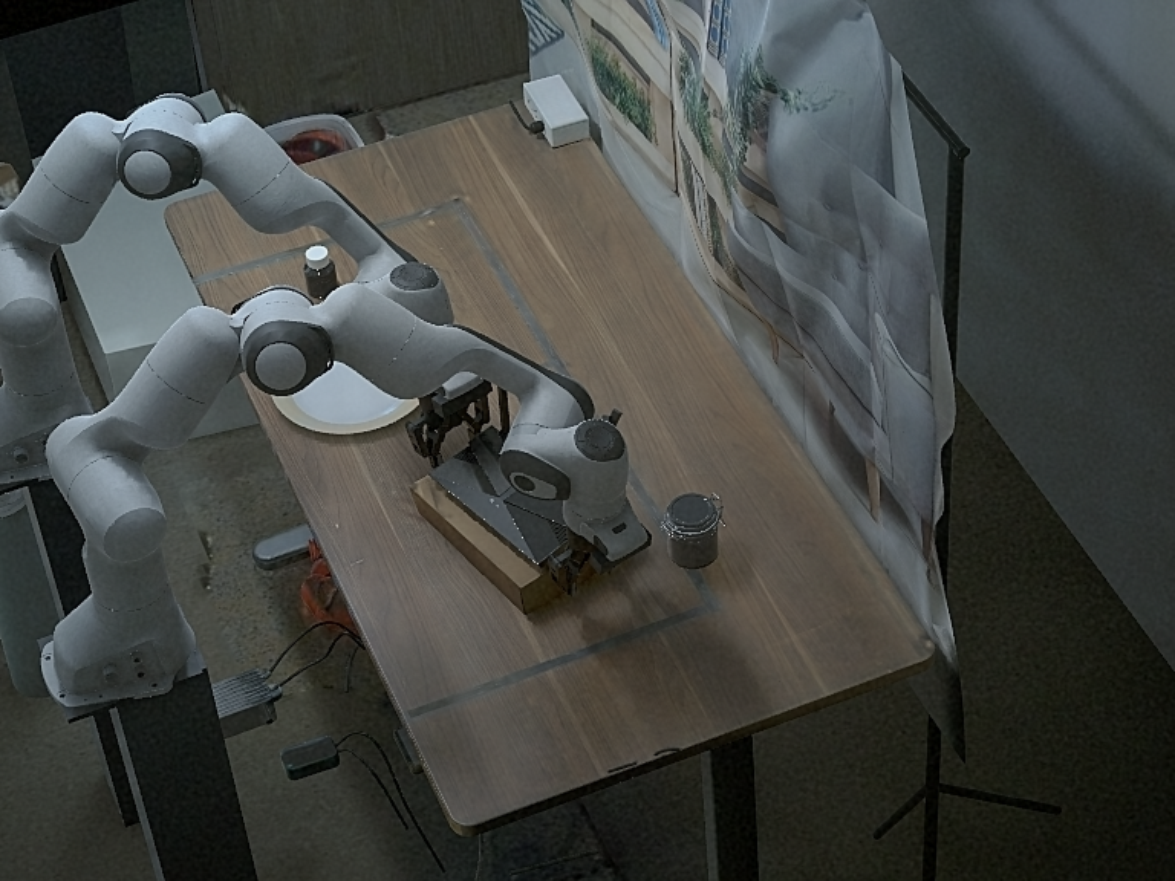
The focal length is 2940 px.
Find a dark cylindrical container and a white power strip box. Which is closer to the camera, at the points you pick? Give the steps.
Dark cylindrical container: at (690, 534), depth ≈ 427.5 cm
White power strip box: at (539, 101), depth ≈ 508.3 cm
Depths: 427.5 < 508.3
Closer to the camera: dark cylindrical container
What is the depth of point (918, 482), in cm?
406.9
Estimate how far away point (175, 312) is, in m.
5.739
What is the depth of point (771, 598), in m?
4.278
